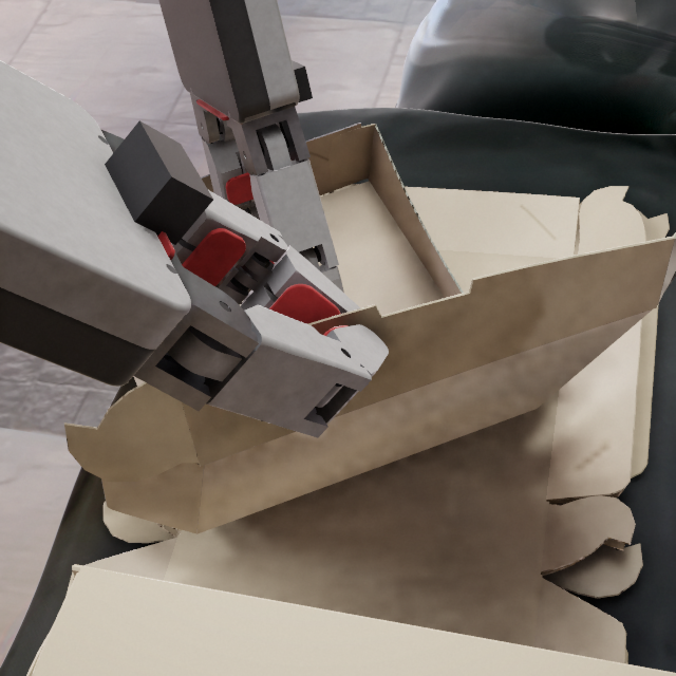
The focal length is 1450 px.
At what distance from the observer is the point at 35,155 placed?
0.528 metres

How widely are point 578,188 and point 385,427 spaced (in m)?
0.443

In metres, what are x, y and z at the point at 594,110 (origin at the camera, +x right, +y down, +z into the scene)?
(0.225, -0.200, 1.269)

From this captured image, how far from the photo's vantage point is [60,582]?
0.940 m

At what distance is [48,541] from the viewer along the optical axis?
218.4 cm

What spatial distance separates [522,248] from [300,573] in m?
0.330

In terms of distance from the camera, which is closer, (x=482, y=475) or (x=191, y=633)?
(x=191, y=633)

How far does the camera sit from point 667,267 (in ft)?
2.284

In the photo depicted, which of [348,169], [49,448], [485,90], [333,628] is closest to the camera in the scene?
[333,628]

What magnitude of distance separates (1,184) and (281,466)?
0.321 metres

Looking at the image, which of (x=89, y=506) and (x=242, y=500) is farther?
(x=89, y=506)

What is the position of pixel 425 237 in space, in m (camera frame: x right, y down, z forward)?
(0.062, -0.072, 1.037)

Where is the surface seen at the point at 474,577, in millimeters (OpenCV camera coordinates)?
(85, 149, 903)

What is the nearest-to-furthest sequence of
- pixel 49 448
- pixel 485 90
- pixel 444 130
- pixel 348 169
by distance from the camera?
1. pixel 348 169
2. pixel 444 130
3. pixel 485 90
4. pixel 49 448

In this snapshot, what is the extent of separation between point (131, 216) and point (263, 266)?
12.4 cm

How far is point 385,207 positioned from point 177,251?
0.509 metres

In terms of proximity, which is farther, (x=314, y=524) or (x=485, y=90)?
(x=485, y=90)

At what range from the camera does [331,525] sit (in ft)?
3.084

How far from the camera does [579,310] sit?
701mm

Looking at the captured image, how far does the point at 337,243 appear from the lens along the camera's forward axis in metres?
1.105

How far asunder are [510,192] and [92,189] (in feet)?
2.183

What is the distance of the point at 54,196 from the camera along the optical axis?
510mm

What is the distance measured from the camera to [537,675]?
27.2 cm
